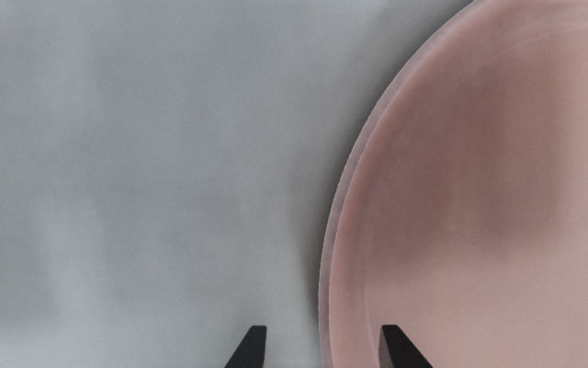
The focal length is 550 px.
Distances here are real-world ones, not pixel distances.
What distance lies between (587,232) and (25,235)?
0.588 feet

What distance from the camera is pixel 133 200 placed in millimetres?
162

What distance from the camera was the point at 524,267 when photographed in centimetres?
18.3

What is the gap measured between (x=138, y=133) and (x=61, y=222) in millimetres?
34

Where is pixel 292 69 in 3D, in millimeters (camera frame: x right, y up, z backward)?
(0, 35, -169)

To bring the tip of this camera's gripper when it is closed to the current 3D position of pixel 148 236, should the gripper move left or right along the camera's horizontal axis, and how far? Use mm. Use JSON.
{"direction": "left", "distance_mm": 51}

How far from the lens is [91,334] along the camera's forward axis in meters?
0.162

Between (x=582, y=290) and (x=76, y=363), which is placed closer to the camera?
(x=76, y=363)

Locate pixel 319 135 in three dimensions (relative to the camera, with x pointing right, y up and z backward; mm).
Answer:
(8, 15, -172)

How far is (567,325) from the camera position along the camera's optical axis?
0.616 feet

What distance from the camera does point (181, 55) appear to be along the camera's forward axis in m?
0.162

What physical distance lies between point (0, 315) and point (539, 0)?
7.28 inches

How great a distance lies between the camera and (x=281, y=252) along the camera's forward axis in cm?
17.2

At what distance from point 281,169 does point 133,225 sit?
4.7cm

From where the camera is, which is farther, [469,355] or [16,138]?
[469,355]

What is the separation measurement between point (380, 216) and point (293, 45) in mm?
59

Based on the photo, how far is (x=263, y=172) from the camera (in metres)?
0.169

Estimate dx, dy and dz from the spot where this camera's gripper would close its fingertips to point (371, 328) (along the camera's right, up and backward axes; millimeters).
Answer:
(17, -5, -31)

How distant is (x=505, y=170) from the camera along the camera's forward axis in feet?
0.589

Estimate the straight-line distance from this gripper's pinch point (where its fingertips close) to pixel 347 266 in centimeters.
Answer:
2.9

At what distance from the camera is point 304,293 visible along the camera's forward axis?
0.174m

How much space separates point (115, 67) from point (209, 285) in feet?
0.231

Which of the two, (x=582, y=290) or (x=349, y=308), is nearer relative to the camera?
(x=349, y=308)

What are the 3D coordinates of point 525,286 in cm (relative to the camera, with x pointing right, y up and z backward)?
(7.8, -3.4, -18.4)
